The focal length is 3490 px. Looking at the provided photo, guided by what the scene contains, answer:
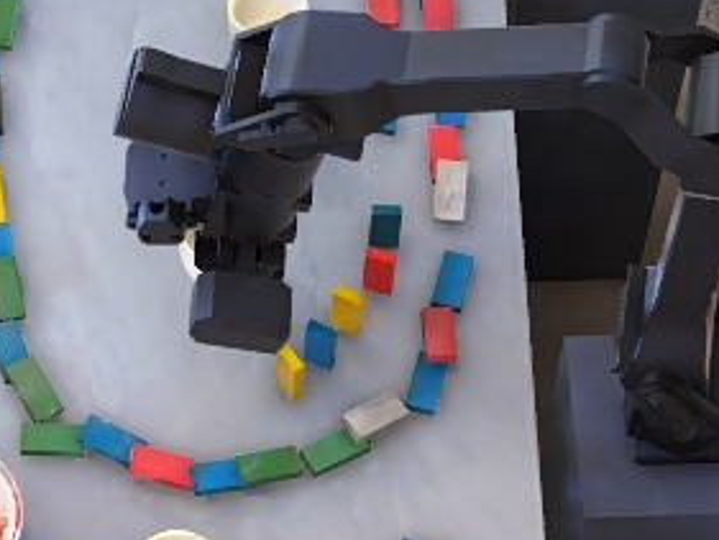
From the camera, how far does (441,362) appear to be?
2.38m

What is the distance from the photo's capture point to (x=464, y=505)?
2335mm

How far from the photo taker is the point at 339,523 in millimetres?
2323

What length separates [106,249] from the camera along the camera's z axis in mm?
2423

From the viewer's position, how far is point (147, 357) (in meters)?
2.38

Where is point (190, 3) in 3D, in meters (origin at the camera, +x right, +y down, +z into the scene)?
(-0.123, -0.193, 2.534)

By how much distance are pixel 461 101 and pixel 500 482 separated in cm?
38.0

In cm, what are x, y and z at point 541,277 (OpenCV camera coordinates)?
(15.5, 0.7, 296.9)

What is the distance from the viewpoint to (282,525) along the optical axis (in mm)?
2320

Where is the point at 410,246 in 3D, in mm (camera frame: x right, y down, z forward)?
(36, -16, 2437)

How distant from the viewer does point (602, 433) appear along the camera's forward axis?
237.1 cm

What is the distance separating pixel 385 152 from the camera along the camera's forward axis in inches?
97.50

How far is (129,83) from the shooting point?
2127 mm
